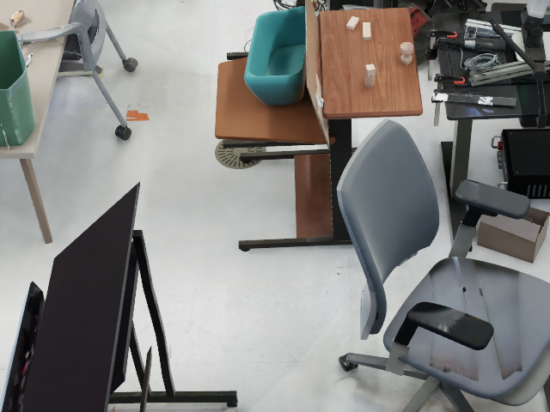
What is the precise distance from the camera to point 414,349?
11.645 ft

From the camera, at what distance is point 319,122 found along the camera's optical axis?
4.014 meters

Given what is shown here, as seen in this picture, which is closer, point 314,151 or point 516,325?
point 516,325

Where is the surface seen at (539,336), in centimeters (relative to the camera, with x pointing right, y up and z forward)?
(81.5, -40.2, 356.4)

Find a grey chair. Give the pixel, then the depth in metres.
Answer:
[458, 337], 3.263 metres

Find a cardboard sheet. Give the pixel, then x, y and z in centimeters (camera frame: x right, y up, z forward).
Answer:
(314,69), at (14.3, 49.1, 413.9)

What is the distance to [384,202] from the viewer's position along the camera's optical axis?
354.7 cm

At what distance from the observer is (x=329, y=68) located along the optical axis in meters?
4.204

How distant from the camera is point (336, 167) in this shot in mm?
4266

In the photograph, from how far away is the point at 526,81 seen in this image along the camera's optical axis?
13.526 ft

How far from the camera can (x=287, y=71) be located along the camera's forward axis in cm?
441.4

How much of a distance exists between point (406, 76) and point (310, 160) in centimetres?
84.7

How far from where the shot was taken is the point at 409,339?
11.315 ft

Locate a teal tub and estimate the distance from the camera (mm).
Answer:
[278, 63], 4451 mm

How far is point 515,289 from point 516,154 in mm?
1149

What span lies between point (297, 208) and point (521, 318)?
1329 millimetres

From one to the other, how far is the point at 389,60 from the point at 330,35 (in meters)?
0.265

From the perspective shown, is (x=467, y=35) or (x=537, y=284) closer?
(x=537, y=284)

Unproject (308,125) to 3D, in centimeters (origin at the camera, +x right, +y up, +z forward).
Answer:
(12.0, 29.2, 420.3)

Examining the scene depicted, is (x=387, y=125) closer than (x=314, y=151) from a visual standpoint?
Yes
